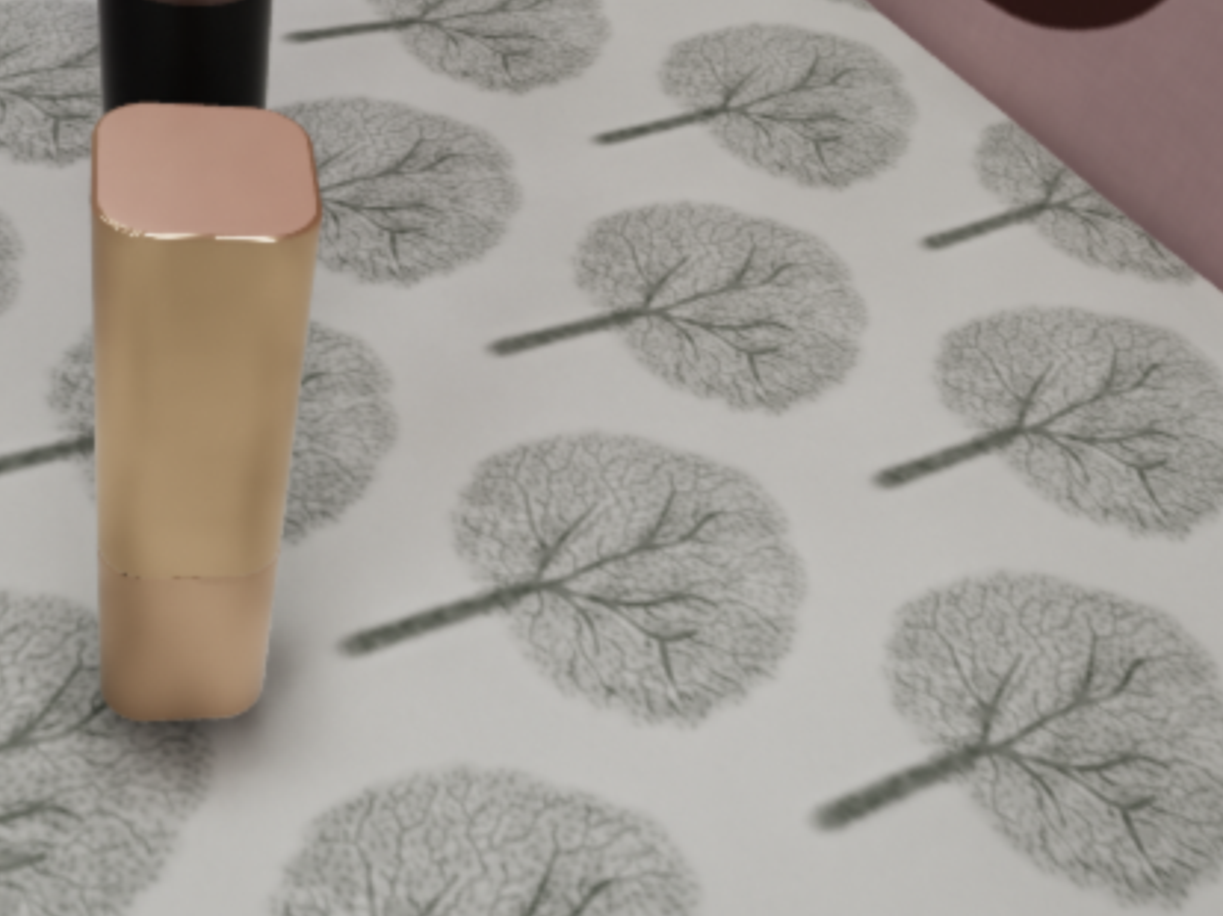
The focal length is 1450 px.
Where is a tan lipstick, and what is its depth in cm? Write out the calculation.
Location: (163, 672)
Endpoints: (97, 635), (268, 635)
Size in the image = 268 − 97 = 171 px
Physical size ≈ 1.9 cm
Distance = focal length × physical size / size in the image = 1450 × 1.9 / 171 = 16.1 cm
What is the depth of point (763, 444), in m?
0.222
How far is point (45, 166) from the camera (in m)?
0.242
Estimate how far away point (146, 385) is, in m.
0.132
